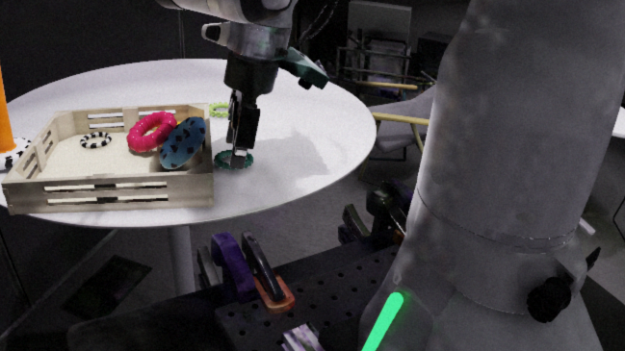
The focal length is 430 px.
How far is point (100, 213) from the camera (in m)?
0.555
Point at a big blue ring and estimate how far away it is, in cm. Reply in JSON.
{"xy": [186, 148], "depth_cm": 61.7}
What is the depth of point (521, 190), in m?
0.182
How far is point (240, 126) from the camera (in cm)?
57.9
